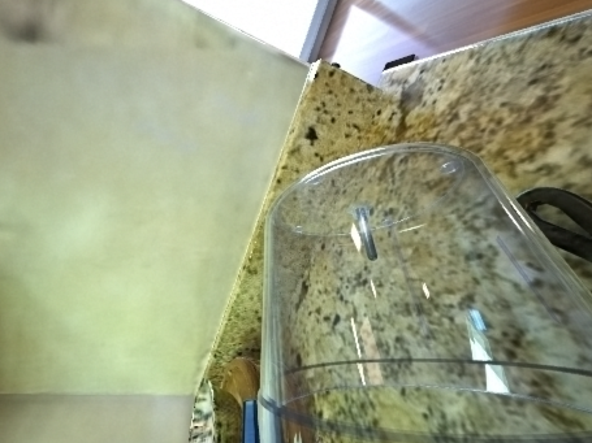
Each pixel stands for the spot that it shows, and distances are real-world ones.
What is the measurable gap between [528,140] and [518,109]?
2.9 cm

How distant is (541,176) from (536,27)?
0.122 meters

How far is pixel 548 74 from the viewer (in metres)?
0.212

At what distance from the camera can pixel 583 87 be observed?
0.642ft

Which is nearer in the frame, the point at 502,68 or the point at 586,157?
the point at 586,157

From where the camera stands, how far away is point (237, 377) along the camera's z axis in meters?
0.367

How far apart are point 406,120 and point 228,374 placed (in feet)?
1.499

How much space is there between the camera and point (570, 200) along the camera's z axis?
0.160m

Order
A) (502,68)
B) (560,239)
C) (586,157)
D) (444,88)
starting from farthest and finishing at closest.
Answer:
(444,88)
(502,68)
(586,157)
(560,239)

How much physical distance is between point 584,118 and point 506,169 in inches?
1.69

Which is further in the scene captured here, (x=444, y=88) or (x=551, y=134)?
(x=444, y=88)

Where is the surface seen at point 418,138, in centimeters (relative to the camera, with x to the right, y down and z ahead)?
(11.7, -9.0, 29.1)

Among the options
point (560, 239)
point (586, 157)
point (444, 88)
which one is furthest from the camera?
point (444, 88)

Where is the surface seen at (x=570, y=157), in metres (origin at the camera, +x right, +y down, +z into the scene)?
(0.163, -0.041, 0.192)

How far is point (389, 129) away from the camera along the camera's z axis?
33.0 cm

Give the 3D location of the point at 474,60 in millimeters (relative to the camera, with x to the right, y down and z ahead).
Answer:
(151, -149, 261)

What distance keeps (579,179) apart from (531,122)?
5.4 centimetres

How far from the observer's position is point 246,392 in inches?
12.92

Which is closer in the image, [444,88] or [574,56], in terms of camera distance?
[574,56]

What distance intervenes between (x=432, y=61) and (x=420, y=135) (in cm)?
8.6

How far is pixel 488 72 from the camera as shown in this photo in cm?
24.8

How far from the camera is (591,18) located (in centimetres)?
20.1

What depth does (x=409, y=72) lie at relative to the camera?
32.6cm
